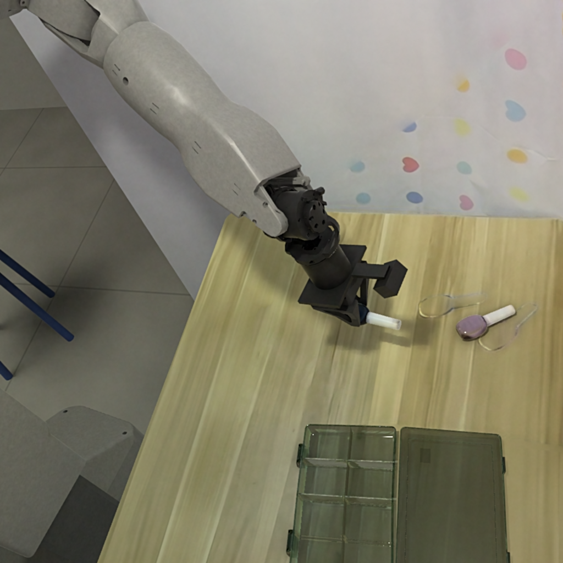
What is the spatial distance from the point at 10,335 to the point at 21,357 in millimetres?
121

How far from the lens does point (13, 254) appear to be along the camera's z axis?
2485mm

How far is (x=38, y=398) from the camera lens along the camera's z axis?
80.43 inches

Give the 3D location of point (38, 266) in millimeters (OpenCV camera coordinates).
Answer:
(-910, -55, 2405)

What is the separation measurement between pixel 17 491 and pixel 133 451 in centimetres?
53.1

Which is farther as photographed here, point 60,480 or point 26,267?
point 26,267

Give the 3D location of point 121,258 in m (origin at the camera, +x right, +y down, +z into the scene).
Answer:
(-0.578, -0.082, 2.317)

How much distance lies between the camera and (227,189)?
0.784 metres

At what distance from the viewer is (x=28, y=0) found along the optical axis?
2.747ft

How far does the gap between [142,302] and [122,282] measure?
130 millimetres

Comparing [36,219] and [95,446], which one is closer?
[95,446]

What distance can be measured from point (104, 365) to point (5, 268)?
2.315 feet

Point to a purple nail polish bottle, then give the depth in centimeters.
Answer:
(474, 326), 94.2 centimeters

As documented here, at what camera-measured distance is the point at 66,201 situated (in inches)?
102.01

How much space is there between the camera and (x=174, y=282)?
218.1cm

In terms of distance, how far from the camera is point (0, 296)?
2366 mm

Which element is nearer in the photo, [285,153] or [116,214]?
[285,153]

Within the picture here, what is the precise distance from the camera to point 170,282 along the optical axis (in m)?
2.187
